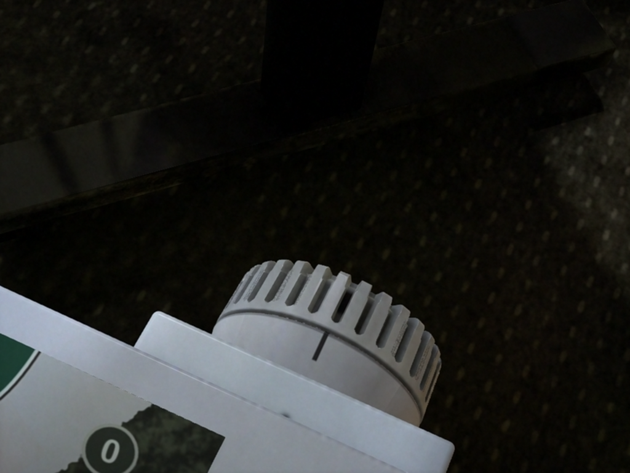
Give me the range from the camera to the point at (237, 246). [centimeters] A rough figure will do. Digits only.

94

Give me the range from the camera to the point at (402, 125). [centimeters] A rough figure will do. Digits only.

103

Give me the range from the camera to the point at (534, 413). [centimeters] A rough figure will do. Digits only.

88

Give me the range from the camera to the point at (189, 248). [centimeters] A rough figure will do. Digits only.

94

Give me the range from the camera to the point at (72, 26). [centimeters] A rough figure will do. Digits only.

105

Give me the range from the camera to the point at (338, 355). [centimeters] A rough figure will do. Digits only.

26

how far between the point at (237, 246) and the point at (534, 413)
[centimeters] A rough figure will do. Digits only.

29

